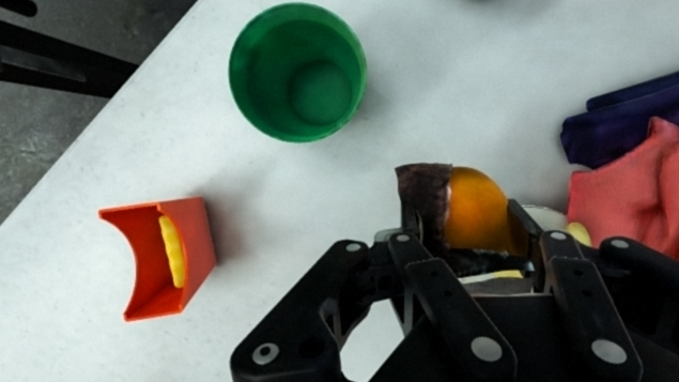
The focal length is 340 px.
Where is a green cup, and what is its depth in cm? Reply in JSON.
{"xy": [305, 62], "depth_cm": 26.4}
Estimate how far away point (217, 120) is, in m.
0.272
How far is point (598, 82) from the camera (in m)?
0.279
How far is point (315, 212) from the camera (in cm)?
28.1
